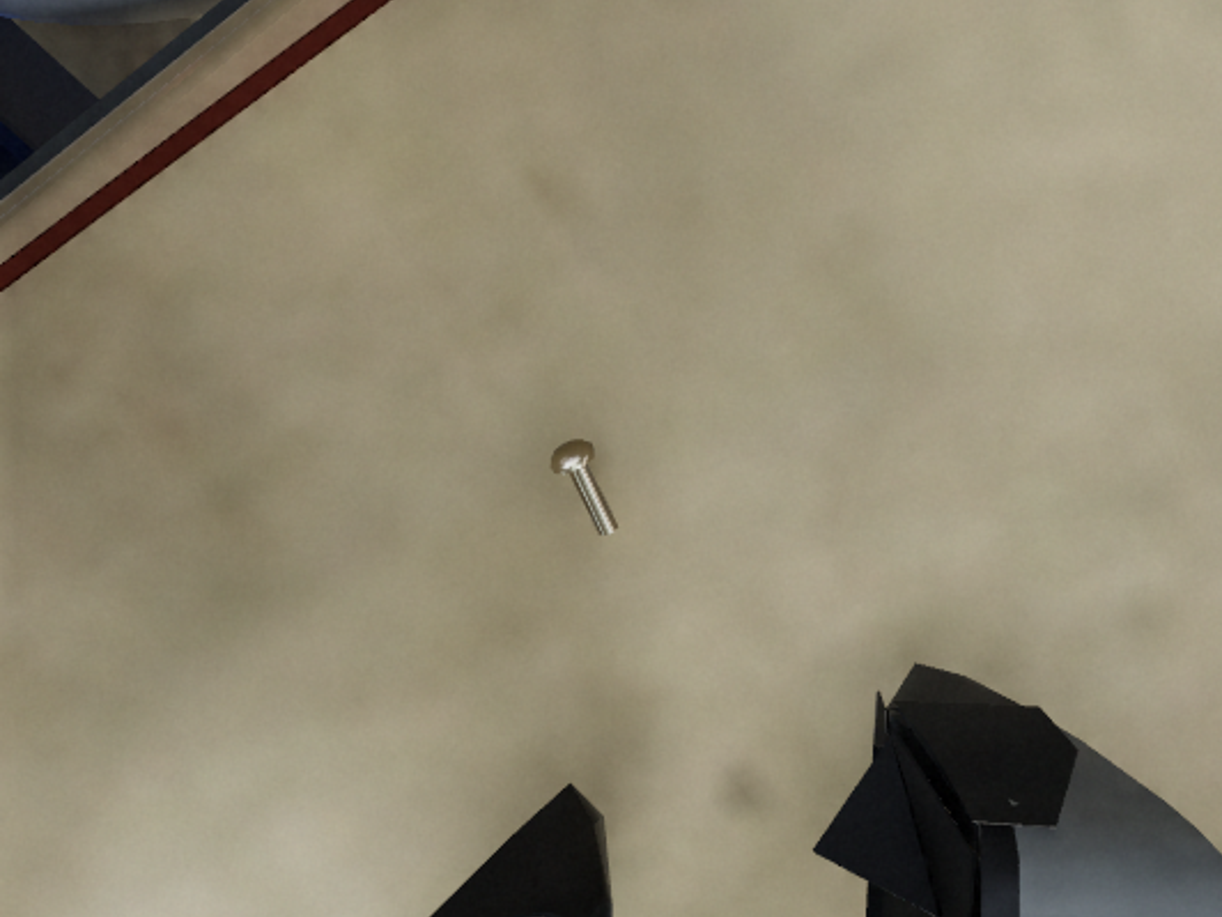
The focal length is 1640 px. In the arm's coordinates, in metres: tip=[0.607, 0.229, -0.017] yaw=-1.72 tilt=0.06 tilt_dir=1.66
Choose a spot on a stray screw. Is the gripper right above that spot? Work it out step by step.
Stray screw: at (573, 456)
Going straight down, the gripper lands at: (732, 722)
Gap right in the image ≈ -0.017 m
Gap up in the image ≈ 0.032 m
Image right, in the arm's axes = (cos(yaw), sin(yaw)) = (cos(-1.72), sin(-1.72)) = (-0.149, -0.989)
Image up, in the arm's axes = (-sin(yaw), cos(yaw)) = (0.989, -0.149)
Move = gap right × image right + gap up × image up = -0.017 × (-0.149, -0.989) + 0.032 × (0.989, -0.149) = (0.034, 0.012) m
Target = tip + move = (0.607, 0.229) + (0.034, 0.012) = (0.641, 0.241) m
Distance to move = √(0.034² + 0.012²) = 0.036 m
Lined up (within 0.02 m)? 0.036 ≥ 0.02, so no
